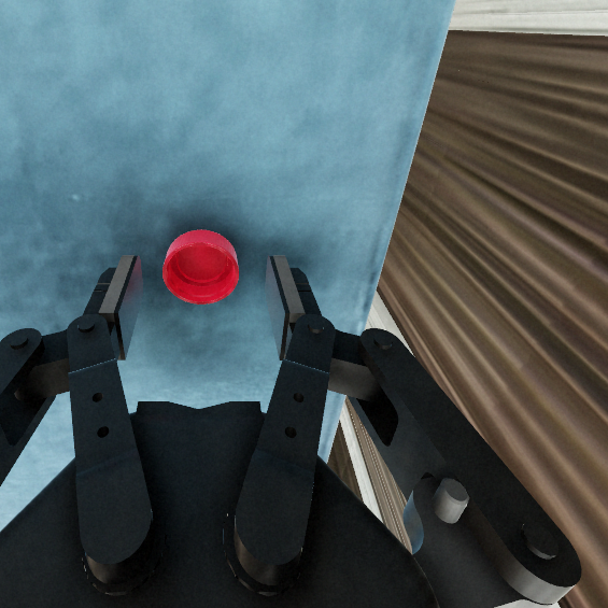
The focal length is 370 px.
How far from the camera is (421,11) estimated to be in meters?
0.12

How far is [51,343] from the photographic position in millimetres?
103

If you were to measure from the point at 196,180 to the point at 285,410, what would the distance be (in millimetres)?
92

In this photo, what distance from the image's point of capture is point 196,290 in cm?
16.6

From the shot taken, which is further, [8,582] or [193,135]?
[193,135]

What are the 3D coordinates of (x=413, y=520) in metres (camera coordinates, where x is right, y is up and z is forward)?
(0.019, -0.042, 0.100)

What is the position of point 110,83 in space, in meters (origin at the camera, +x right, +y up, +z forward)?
(-0.068, 0.079, 0.103)

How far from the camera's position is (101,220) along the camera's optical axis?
0.451 feet

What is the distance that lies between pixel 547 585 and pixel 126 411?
0.265ft

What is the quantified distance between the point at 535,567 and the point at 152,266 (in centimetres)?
14.1

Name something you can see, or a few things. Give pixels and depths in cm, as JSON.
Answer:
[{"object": "red cap", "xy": [213, 262], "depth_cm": 16.1}]

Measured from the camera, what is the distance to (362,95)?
0.421 feet

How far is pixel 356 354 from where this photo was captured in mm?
125

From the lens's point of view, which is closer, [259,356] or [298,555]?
[298,555]

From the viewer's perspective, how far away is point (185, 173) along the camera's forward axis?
0.13m

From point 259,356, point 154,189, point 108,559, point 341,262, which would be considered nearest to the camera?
point 108,559

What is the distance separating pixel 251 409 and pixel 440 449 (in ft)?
0.14

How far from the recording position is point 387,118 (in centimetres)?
13.7
